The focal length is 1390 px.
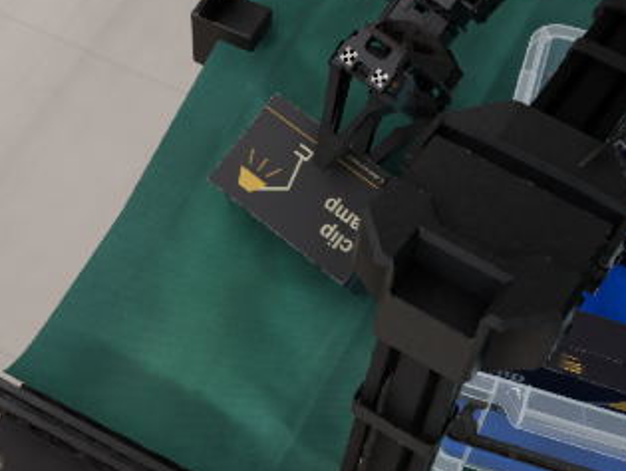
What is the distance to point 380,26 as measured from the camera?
3.412 feet

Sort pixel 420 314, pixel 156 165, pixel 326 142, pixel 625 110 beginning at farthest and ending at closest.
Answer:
pixel 156 165 → pixel 326 142 → pixel 625 110 → pixel 420 314

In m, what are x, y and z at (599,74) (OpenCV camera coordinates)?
(0.141, -0.080, 0.696)

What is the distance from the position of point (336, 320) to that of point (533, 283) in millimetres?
513

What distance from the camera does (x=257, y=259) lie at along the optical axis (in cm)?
112.0

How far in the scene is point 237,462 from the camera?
1.026m

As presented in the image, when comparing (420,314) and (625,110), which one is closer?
(420,314)

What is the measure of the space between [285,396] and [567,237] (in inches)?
18.92

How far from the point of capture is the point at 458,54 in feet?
4.060

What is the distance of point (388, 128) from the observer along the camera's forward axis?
119.3 cm

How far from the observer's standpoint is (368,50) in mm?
1032

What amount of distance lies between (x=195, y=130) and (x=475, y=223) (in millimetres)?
604

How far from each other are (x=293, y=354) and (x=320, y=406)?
1.86 inches

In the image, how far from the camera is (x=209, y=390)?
105.9cm

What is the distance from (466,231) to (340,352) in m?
0.484

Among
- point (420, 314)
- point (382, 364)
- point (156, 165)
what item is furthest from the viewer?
point (156, 165)

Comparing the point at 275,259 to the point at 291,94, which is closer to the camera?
the point at 275,259

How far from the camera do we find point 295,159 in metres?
1.088

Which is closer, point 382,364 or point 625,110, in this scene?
point 382,364

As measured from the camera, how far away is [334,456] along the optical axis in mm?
1036

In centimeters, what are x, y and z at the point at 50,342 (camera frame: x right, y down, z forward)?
(-20.3, 8.3, 107.2)

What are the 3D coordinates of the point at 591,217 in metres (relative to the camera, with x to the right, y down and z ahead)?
(0.121, -0.008, 0.622)
